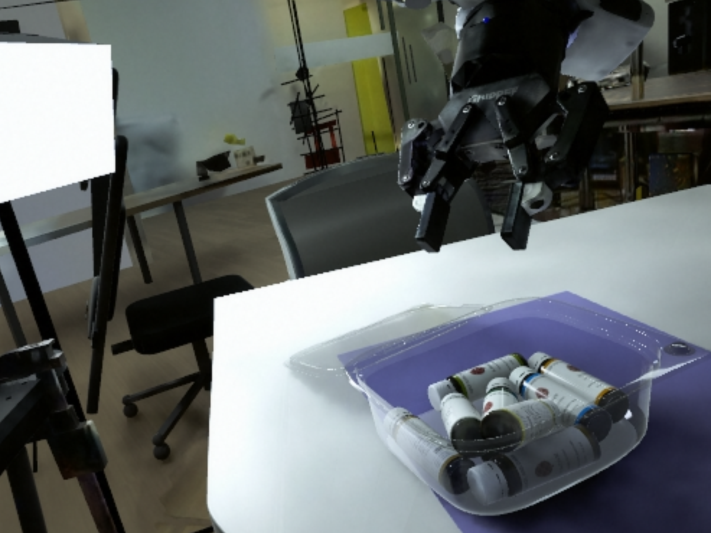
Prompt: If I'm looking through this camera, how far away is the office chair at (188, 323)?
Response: Around 1740 mm

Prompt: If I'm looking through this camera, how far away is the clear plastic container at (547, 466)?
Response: Around 320 mm

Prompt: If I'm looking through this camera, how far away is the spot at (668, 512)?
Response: Around 314 mm

